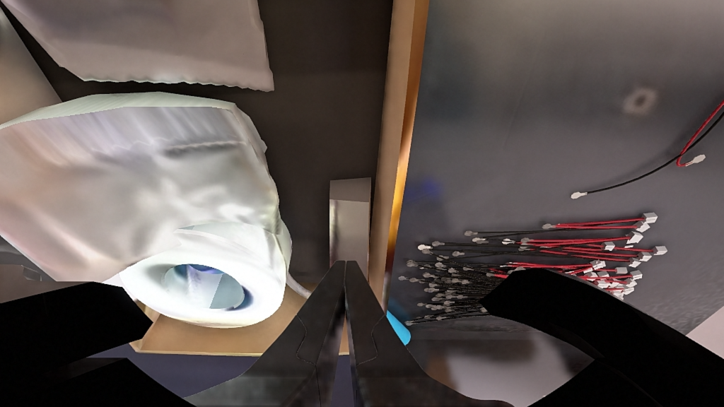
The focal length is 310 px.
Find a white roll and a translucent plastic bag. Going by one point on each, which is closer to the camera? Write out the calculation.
White roll: pixel (225, 268), depth ≈ 12.2 cm
Translucent plastic bag: pixel (187, 151), depth ≈ 9.5 cm
Depths: 9.5 < 12.2
Answer: translucent plastic bag
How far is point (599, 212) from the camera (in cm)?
16.7
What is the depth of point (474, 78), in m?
0.123
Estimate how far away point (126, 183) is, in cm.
9.2
